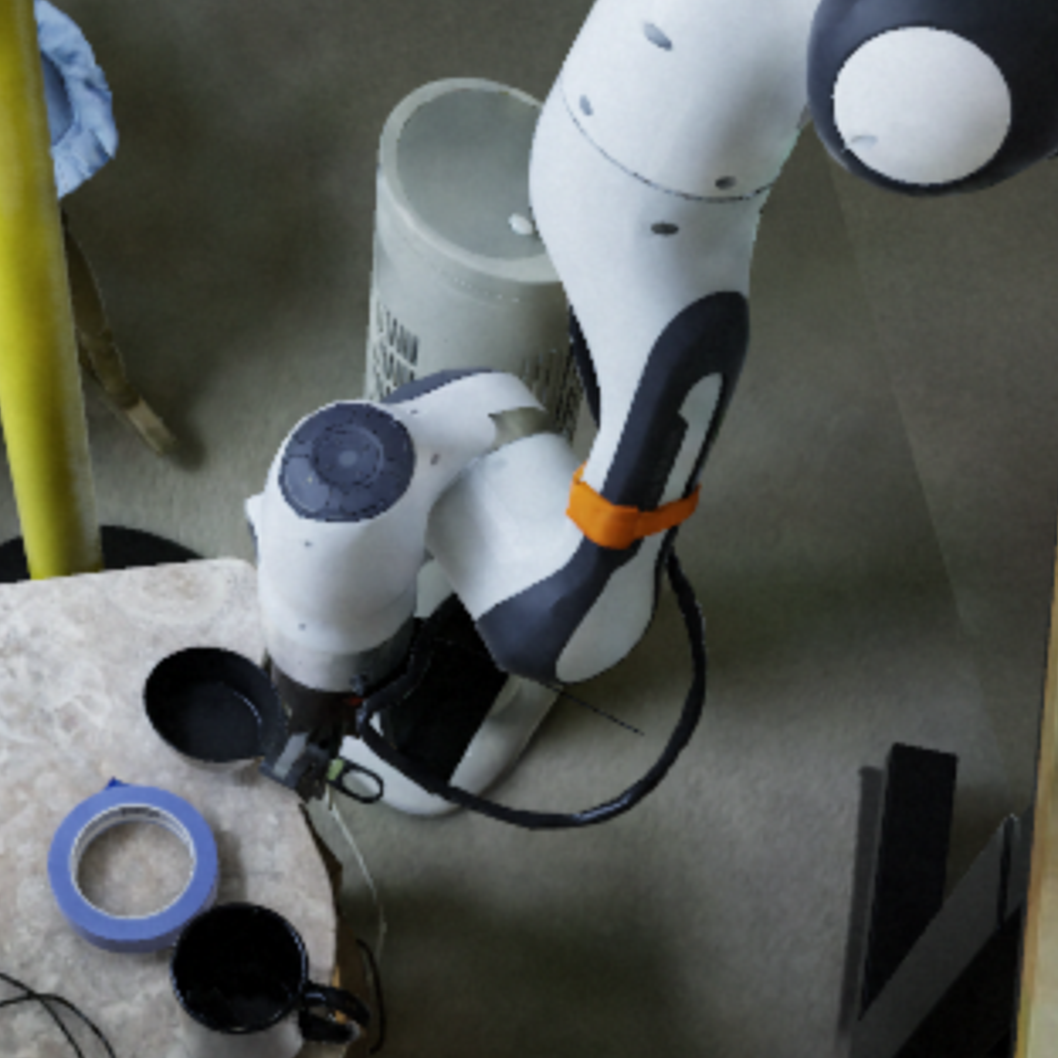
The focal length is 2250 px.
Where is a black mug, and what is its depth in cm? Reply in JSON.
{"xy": [252, 947], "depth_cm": 140.4}
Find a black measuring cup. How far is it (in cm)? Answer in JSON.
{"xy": [232, 713], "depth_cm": 150.7}
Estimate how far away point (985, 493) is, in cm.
224.7
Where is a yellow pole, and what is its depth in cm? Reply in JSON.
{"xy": [49, 466], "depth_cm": 171.1}
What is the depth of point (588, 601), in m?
1.145
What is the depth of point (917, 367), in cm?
231.1
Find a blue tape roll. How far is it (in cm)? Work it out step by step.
Location: (72, 846)
Edges: (71, 928), (192, 807)
Apparent size = sqrt((192 - 71)**2 + (928 - 807)**2) = 171 px
Real size ~ 11.0 cm
Depth = focal length * real size / apparent size = 2250 * 11.0 / 171 = 144.7 cm
